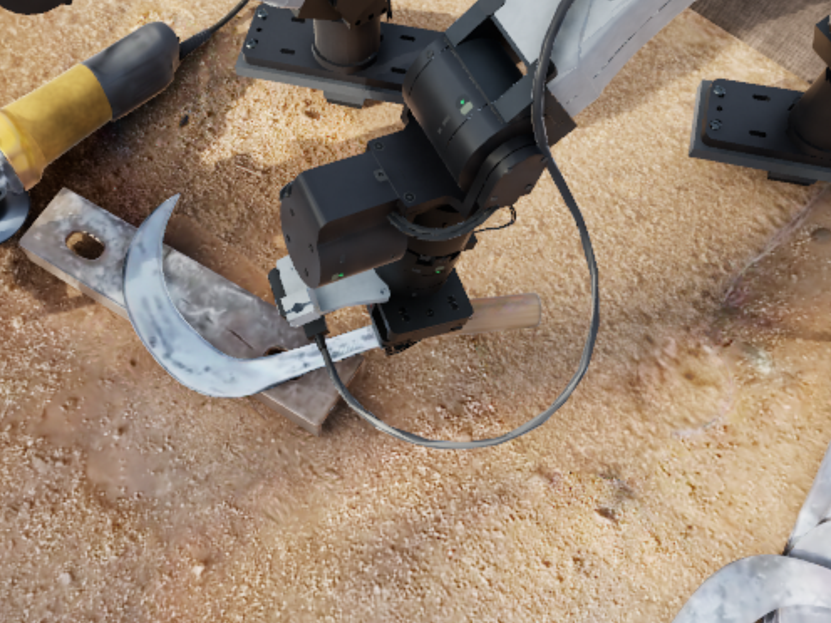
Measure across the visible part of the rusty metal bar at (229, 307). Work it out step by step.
Physical size ≈ 5.9 cm
Opposite edges: (210, 343), (241, 288)
Size in the image = sqrt((241 - 210)^2 + (343 - 288)^2) = 63 px
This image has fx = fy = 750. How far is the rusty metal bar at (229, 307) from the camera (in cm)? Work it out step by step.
Distance from the camera = focal length * physical size / size in the image = 750 * 5.9 / 63 = 70.2 cm
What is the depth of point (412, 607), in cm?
62.1
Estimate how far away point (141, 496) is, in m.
0.665
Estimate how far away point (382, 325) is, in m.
0.547
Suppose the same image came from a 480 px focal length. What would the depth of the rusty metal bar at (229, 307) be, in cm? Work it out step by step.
Distance from the camera = focal length * physical size / size in the image = 480 * 5.9 / 63 = 45.0 cm
